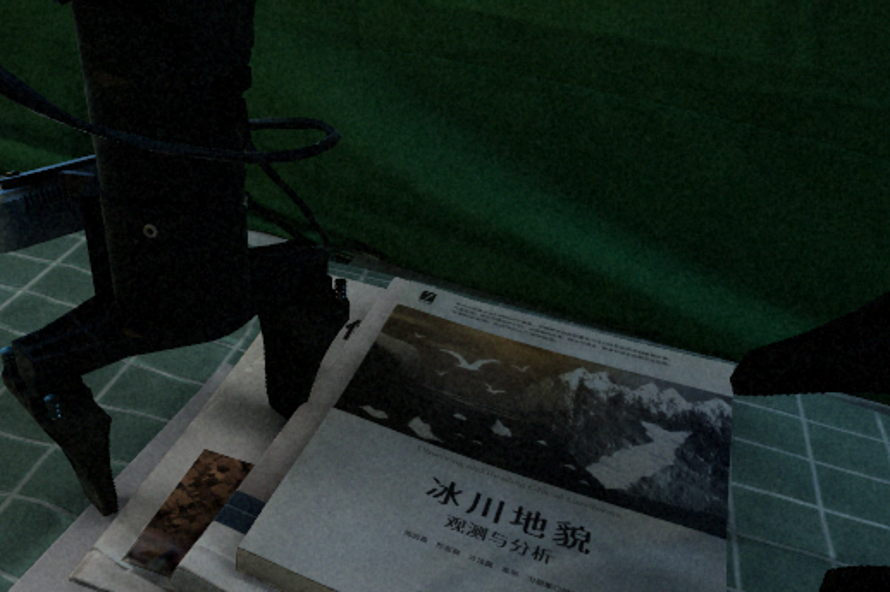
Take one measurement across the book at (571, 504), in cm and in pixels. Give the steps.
Actual size: about 18.6 cm
Opposite edges: (330, 410), (726, 565)
Apparent size = sqrt((726 - 330)^2 + (565 - 410)^2) = 425 px
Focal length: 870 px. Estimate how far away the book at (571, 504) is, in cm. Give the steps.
Depth = focal length * actual size / apparent size = 870 * 18.6 / 425 = 38.1 cm
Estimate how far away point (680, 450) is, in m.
0.421
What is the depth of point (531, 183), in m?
0.564
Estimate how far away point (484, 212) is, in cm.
56.5
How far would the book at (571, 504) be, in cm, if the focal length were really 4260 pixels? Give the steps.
Depth = focal length * actual size / apparent size = 4260 * 18.6 / 425 = 186.4 cm
